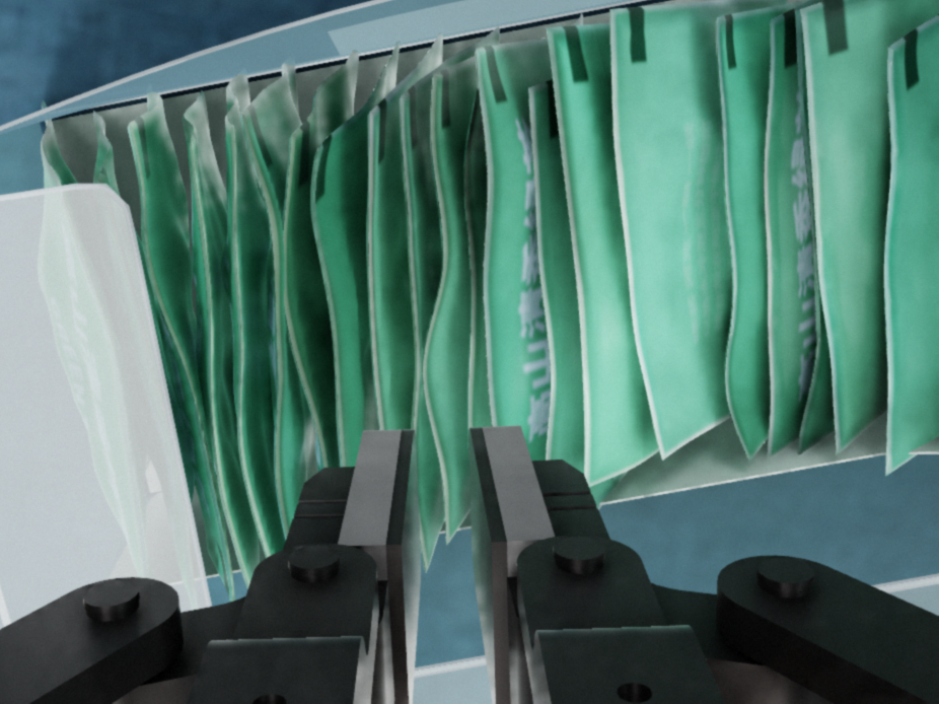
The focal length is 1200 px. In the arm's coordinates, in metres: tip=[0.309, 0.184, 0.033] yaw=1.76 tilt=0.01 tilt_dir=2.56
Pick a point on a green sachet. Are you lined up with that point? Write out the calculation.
Green sachet: pixel (158, 161)
Going straight down, the gripper lands at: (437, 371)
Error right in the picture ~ -0.046 m
Error up in the picture ~ 0.039 m
Picture right, in the arm's axes = (cos(yaw), sin(yaw)) = (cos(1.76), sin(1.76)) = (-0.188, 0.982)
Picture up, in the arm's axes = (-sin(yaw), cos(yaw)) = (-0.982, -0.188)
Move = error right * picture right + error up * picture up = -0.046 * (-0.188, 0.982) + 0.039 * (-0.982, -0.188) = (-0.030, -0.053) m
New position = tip + move = (0.309, 0.184) + (-0.030, -0.053) = (0.279, 0.131) m
Length of the move = sqrt((-0.030)**2 + (-0.053)**2) = 0.061 m
Lined up (within 0.02 m)? 0.061 >= 0.02, so no
